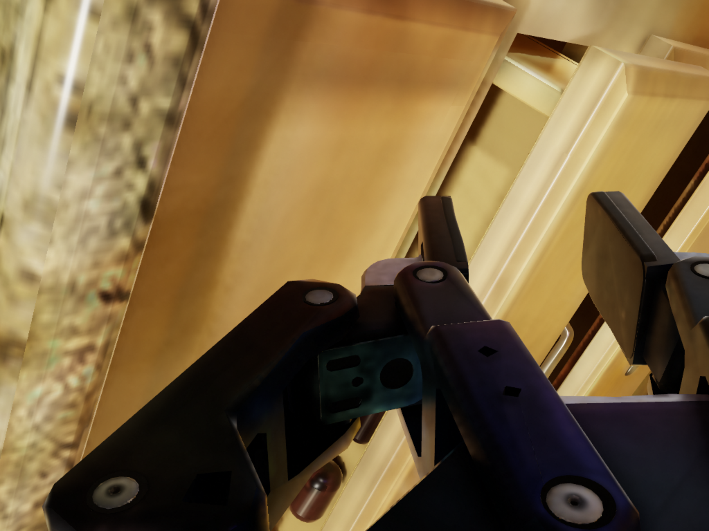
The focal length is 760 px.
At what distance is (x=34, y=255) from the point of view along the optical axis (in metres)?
0.143

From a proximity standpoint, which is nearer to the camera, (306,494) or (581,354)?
(306,494)

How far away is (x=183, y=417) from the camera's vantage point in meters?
0.092

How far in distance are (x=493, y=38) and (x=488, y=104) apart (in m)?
0.153

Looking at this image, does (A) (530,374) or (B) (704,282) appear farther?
(B) (704,282)

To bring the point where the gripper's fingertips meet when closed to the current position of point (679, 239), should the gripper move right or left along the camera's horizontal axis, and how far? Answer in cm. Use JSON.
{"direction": "right", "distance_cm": 20.6}

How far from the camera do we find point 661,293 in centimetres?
12.9

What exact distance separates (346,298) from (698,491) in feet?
0.185

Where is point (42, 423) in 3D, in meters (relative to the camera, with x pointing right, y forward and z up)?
(-0.070, 0.170, -0.036)

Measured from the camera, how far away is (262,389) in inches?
3.93

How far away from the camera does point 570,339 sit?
0.544m

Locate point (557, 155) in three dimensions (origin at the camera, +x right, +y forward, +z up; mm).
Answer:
(76, 285, 41)

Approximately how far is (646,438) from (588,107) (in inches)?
8.10

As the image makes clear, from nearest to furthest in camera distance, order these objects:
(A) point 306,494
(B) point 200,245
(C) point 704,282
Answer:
1. (C) point 704,282
2. (B) point 200,245
3. (A) point 306,494

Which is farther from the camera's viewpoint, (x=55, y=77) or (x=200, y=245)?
(x=200, y=245)

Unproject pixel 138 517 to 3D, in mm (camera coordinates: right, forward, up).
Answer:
(-22, 78, -26)

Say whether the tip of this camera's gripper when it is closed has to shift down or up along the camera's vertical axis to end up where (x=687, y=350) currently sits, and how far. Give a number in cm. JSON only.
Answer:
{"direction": "down", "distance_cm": 2.0}

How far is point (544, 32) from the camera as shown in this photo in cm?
33.4

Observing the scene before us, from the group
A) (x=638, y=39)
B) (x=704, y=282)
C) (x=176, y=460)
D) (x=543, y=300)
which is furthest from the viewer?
(x=638, y=39)

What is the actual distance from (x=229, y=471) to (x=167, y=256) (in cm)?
14.1

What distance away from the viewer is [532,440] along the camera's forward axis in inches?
3.15

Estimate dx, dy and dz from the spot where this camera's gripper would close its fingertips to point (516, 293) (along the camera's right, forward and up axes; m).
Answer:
(0.033, 0.155, -0.019)

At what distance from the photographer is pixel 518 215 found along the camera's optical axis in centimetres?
29.9

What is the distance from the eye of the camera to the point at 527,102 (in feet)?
1.056

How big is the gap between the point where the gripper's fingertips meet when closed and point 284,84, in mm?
79

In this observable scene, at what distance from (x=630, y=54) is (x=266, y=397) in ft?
0.808

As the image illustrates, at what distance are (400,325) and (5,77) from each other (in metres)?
0.082
